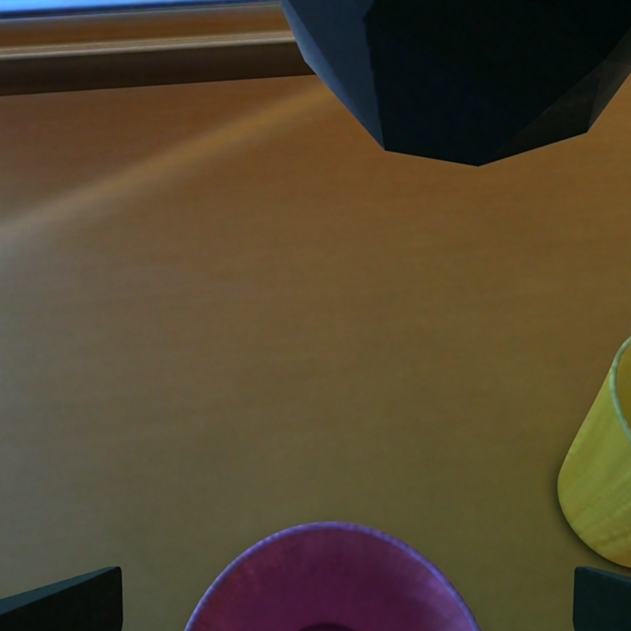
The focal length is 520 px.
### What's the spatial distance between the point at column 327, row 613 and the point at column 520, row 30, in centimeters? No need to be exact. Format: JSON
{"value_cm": 21}

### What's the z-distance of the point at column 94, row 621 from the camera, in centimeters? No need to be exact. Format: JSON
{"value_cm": 10}

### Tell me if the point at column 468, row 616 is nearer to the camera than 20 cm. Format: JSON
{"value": true}

